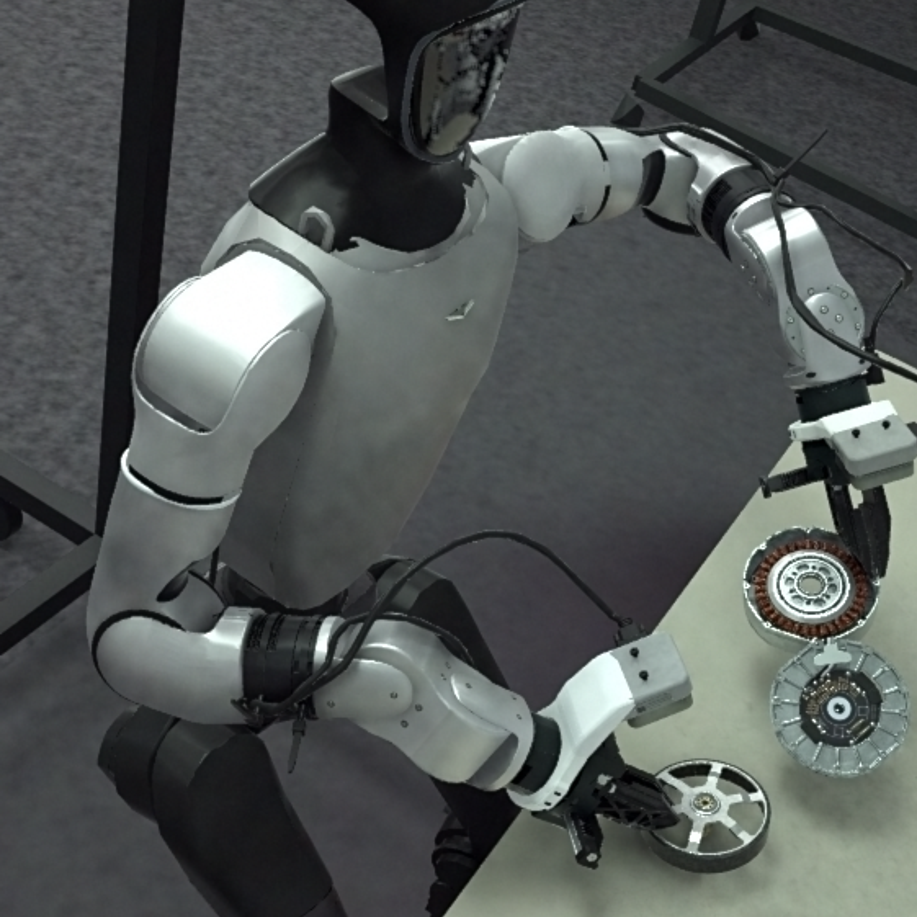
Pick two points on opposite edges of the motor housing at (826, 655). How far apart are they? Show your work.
Physical size: about 18.9 cm
Edge pixels: (793, 526), (858, 776)
Size in the image = sqrt((858 - 793)^2 + (776 - 526)^2) = 258 px
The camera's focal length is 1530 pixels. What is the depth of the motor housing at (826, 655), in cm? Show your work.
Distance from the camera = focal length * physical size / size in the image = 1530 * 18.9 / 258 = 112.1 cm
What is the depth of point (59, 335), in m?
2.521
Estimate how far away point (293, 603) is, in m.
1.035
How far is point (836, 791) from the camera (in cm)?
107.2
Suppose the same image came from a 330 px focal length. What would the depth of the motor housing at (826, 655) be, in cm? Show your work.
Distance from the camera = focal length * physical size / size in the image = 330 * 18.9 / 258 = 24.2 cm
